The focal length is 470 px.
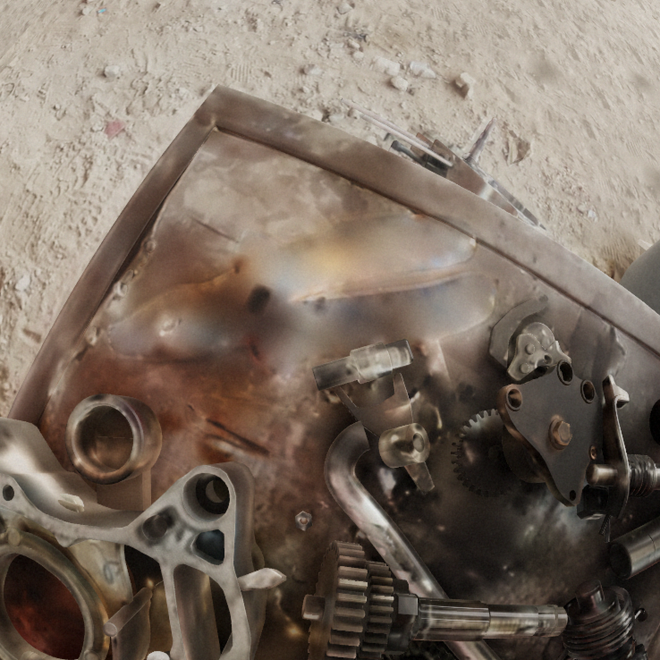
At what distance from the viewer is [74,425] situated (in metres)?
0.186

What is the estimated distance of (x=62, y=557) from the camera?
0.552ft

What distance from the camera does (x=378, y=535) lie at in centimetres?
19.9

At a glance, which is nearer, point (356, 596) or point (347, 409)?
point (356, 596)

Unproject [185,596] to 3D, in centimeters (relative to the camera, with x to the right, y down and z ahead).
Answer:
(-5.6, 10.3, 15.8)

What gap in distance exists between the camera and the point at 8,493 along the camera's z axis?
156 millimetres

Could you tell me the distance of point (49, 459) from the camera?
8.16 inches

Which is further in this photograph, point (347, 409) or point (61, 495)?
point (347, 409)

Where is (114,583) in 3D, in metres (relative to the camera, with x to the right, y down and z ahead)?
(-0.092, 0.107, 0.167)

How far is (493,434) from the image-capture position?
22.0cm

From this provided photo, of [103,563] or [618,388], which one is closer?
[103,563]

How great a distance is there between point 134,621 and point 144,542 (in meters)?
0.054

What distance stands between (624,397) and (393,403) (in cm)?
12.8

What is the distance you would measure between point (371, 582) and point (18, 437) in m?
0.178

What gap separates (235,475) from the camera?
175 mm

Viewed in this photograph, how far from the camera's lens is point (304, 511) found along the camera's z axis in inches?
8.40

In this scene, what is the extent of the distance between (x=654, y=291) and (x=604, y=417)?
458mm
